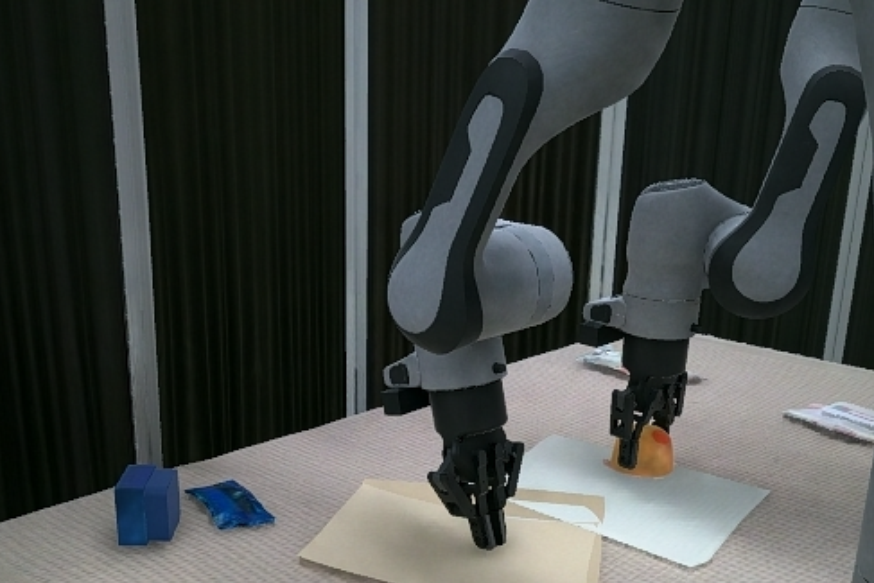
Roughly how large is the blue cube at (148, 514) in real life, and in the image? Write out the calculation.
Real size ≈ 8.5 cm
Edge pixels: (148, 465), (148, 543)
Size in pixels = 543 - 465 = 78 px
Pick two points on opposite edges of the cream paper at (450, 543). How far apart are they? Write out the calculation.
Real size ≈ 29.0 cm
Edge pixels: (321, 531), (600, 559)
Size in pixels = √((600 - 321)² + (559 - 531)²) = 280 px
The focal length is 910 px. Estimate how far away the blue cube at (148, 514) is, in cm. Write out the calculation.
Distance = focal length · real size / size in pixels = 910 · 8.5 / 78 = 99.2 cm
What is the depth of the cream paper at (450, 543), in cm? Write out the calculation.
Distance = focal length · real size / size in pixels = 910 · 29.0 / 280 = 94.2 cm
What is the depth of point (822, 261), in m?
2.057
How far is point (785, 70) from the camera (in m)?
0.960
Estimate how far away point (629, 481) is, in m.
1.098
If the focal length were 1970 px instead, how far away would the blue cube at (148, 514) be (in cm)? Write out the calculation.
Distance = focal length · real size / size in pixels = 1970 · 8.5 / 78 = 214.7 cm
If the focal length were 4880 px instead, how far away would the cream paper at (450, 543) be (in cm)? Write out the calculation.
Distance = focal length · real size / size in pixels = 4880 · 29.0 / 280 = 505.4 cm
